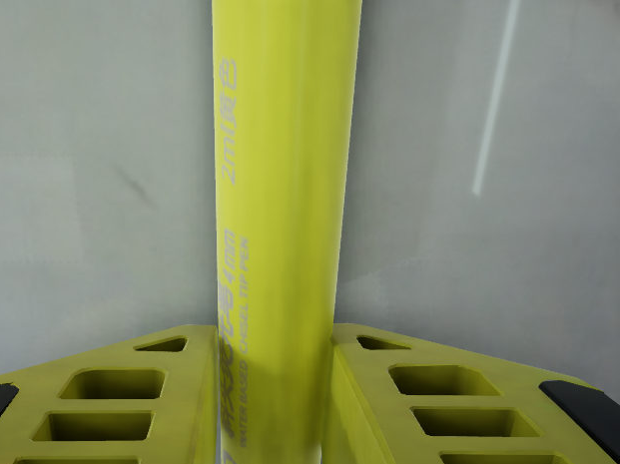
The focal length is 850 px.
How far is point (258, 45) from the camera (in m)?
0.084
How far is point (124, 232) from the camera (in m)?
0.126
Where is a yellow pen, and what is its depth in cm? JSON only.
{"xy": [295, 50], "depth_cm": 8.4}
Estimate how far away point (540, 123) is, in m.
0.118
